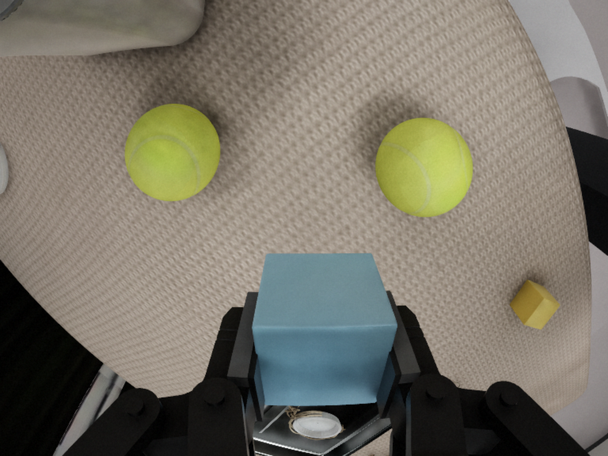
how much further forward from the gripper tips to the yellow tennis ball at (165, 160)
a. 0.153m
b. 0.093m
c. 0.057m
b

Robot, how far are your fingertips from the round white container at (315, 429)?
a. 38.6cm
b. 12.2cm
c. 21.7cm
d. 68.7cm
a

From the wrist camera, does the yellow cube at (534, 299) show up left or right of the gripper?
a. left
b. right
b

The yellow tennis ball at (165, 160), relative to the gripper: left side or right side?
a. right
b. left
b

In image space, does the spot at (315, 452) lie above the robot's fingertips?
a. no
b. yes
a

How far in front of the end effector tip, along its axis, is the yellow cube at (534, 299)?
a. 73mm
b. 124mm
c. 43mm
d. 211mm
b

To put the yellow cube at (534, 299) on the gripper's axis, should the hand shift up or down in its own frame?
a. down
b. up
a

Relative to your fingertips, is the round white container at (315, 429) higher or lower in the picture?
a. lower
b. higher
a

